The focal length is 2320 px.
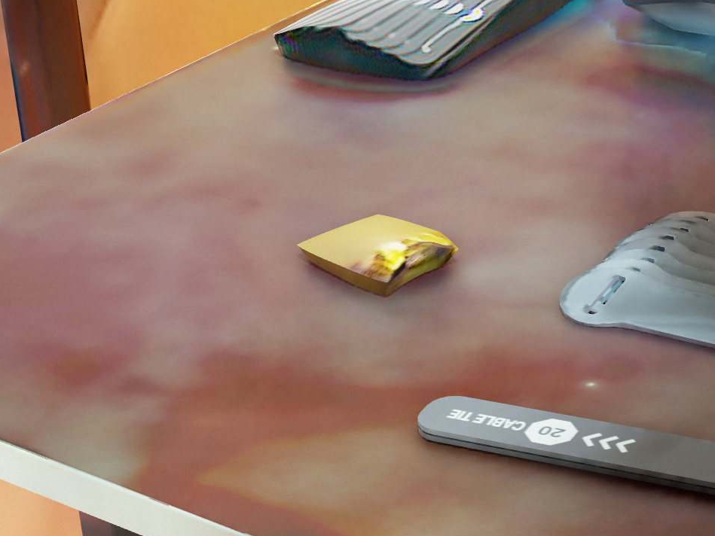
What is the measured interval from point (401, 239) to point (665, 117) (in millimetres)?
148

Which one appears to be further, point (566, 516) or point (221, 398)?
point (221, 398)

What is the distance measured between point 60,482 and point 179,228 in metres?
0.160

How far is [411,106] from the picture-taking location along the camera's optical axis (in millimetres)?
889

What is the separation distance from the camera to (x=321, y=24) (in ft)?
3.036

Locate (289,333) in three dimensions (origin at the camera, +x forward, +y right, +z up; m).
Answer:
(0.726, -0.021, -0.020)

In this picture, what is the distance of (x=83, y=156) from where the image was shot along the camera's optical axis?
87.5 cm

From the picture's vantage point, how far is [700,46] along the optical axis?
3.014 ft

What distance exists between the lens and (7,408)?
2.291 ft

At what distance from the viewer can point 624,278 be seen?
0.725 m

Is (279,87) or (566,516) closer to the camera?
(566,516)

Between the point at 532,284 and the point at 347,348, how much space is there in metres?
0.068

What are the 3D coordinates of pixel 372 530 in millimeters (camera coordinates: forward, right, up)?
(617, 4, -70)

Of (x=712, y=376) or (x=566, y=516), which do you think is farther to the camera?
(x=712, y=376)

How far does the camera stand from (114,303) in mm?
757

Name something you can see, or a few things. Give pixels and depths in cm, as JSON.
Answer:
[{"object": "grey strips", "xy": [676, 314], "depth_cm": 70.4}]

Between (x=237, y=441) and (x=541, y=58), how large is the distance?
30.8 cm

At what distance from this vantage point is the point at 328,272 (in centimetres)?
76.3
